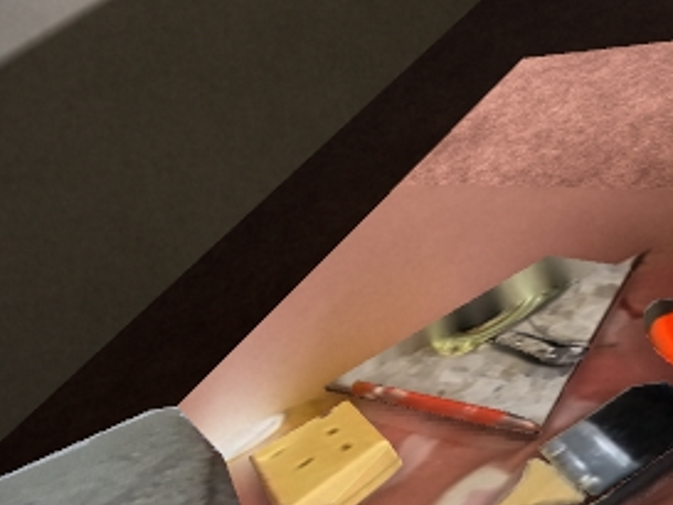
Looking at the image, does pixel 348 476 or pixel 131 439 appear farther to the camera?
pixel 131 439

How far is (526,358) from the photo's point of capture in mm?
521

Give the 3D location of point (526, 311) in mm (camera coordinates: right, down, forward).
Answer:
(135, 42, 556)

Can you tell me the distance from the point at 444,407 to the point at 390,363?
0.279 ft

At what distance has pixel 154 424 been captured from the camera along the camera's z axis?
0.577m

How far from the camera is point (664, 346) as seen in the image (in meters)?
0.449

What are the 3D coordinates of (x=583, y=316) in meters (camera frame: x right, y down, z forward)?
(0.166, 0.043, 0.523)

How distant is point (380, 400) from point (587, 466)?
0.169m

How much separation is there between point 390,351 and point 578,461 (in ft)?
0.653

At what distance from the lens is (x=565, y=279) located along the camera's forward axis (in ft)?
1.841

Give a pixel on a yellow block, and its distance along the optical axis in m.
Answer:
(324, 466), 0.518 m

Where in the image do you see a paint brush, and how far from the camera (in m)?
(587,444), 0.431 m

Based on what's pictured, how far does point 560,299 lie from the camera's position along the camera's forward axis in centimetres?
54.8

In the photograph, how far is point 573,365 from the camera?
0.494 m

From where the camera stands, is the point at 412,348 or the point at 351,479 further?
the point at 412,348

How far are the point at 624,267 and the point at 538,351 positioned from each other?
0.311 ft

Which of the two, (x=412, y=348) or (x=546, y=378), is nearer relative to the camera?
(x=546, y=378)

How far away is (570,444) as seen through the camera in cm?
43.7

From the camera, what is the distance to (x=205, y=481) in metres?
0.506
